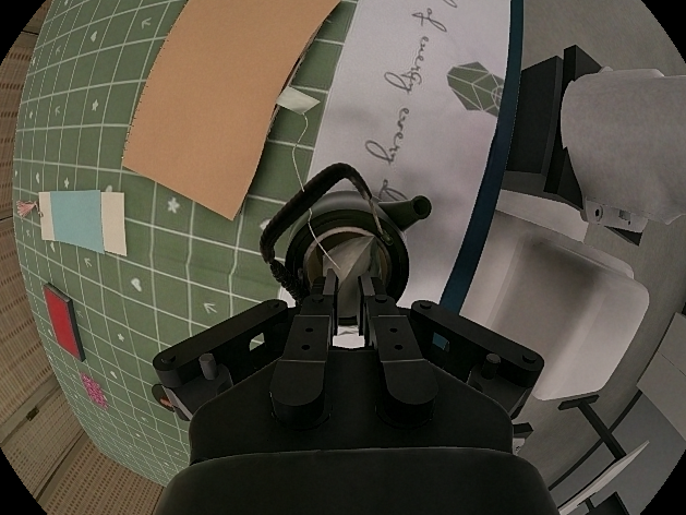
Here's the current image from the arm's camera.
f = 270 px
Q1. I'd like to know which is nearer the camera: the brown spiral notebook at (228, 94) or the red book at (68, 332).
A1. The brown spiral notebook.

Q2. What is the distance between the camera and point (550, 397)? Give it in cm.
A2. 26.7 cm.

Q3. Where along the depth axis is point (445, 32), counting from the camera? Give it in cm.
A3. 16.4 cm.

Q4. closer to camera: point (173, 371) or point (484, 294)?
A4. Point (173, 371).

